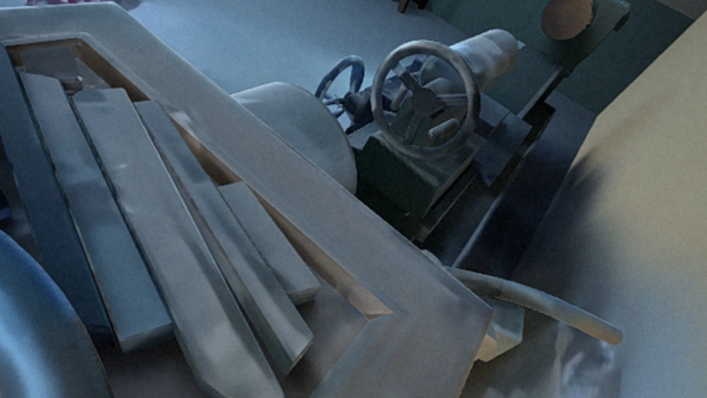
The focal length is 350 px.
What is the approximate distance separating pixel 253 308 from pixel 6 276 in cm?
8.0

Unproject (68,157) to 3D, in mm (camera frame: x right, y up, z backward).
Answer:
(-122, 17, -148)

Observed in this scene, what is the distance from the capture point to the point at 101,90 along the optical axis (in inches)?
6.95

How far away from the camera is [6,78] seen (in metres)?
0.15

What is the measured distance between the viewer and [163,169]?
0.518ft

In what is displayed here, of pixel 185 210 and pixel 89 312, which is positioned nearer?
pixel 89 312

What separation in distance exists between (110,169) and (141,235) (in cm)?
3.7

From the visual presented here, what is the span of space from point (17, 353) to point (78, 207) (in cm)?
9.3

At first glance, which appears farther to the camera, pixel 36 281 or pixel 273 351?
pixel 273 351

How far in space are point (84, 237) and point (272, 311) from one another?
74 mm

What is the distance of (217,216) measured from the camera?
0.502ft

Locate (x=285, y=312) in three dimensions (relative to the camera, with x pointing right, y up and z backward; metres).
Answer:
(-0.028, -0.044, -0.135)

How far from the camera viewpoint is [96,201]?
0.14m

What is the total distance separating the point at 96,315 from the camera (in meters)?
0.11

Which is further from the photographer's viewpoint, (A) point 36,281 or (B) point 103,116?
(B) point 103,116

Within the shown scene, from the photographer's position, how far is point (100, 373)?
61 mm

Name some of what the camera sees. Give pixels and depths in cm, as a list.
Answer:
- flat bar (74,167): 14.6 cm

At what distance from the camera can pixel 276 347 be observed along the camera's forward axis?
130 millimetres
